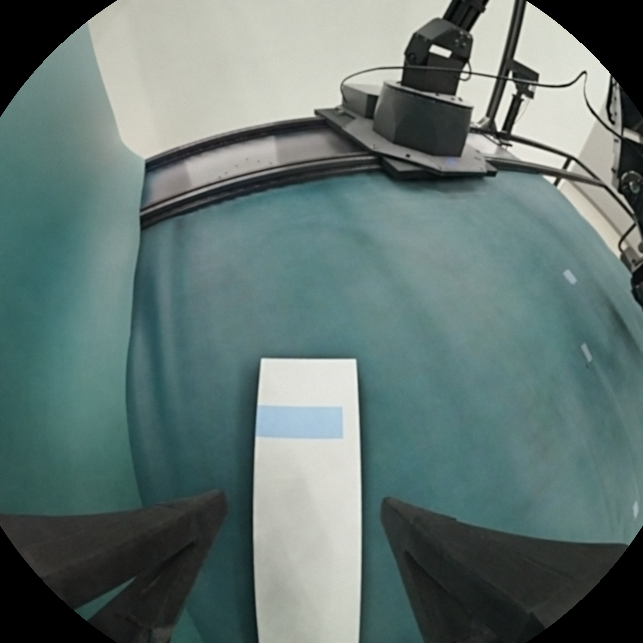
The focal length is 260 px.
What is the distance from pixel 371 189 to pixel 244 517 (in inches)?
11.92

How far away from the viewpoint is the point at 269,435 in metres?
0.122

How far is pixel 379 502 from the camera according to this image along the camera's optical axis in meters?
0.118

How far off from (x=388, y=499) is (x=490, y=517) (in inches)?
4.11

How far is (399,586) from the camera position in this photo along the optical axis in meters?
0.089

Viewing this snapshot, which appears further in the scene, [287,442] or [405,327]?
[405,327]

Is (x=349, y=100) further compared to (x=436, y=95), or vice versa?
(x=349, y=100)

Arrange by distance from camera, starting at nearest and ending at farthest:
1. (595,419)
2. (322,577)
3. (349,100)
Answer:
(322,577) < (595,419) < (349,100)

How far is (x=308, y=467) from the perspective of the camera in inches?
4.50

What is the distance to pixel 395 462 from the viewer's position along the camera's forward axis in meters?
0.129

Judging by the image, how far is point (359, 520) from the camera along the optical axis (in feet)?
0.330

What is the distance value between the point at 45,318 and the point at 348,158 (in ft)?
1.032

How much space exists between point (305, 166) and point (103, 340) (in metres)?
0.246

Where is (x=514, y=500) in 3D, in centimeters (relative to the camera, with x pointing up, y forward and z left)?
(-11.6, 11.0, -12.6)

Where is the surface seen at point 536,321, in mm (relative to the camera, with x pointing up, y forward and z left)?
(0, 177, -189)

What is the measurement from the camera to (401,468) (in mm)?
127

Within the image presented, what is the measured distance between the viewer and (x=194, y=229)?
0.222 meters
